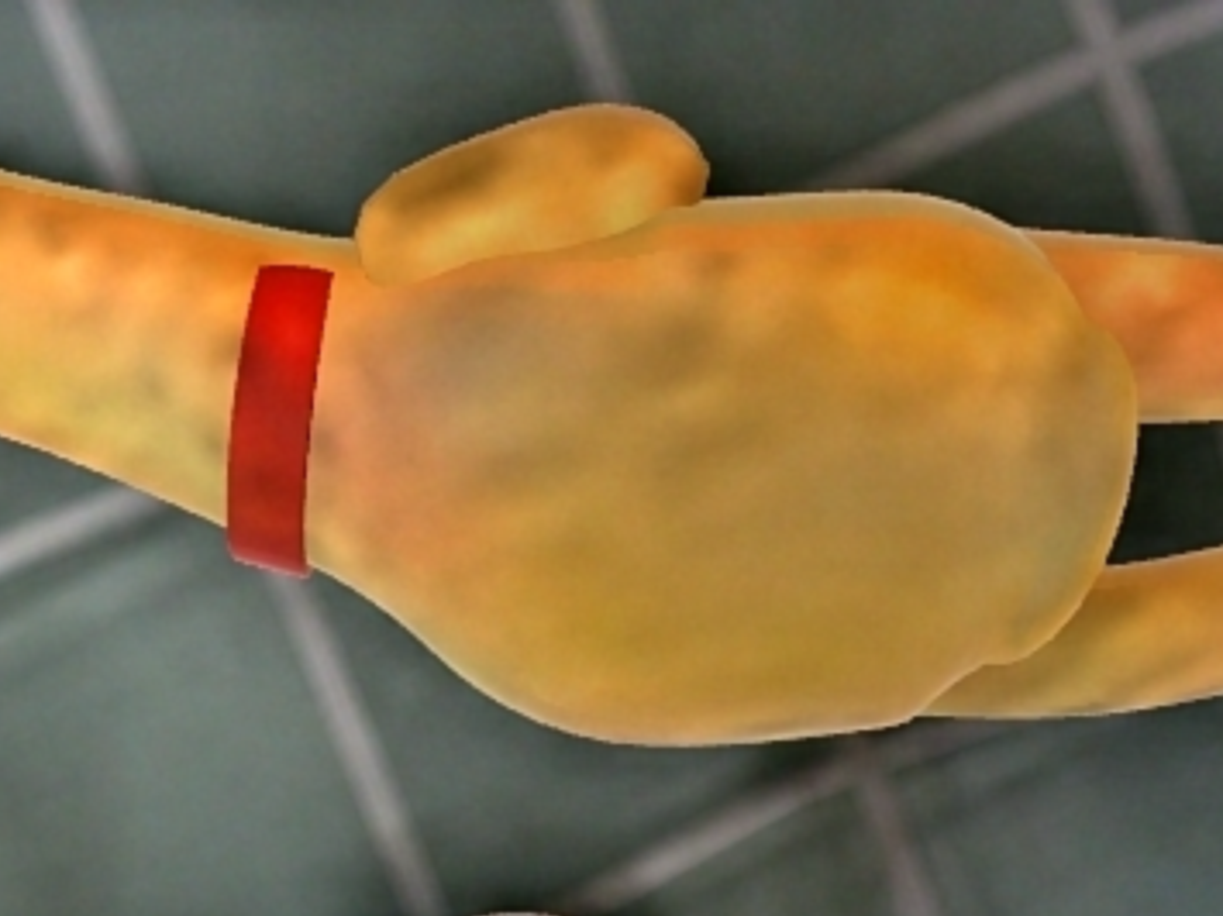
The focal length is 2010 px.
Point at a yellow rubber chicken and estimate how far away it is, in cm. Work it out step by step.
Pixel: (852, 370)
Endpoints: (533, 117), (533, 719)
Size in pixels = 719 - 117 = 602 px
Real size: about 4.4 cm
Depth = focal length * real size / size in pixels = 2010 * 4.4 / 602 = 14.7 cm
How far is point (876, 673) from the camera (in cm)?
14.1
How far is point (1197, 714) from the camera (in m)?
0.167
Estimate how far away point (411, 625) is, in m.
0.147
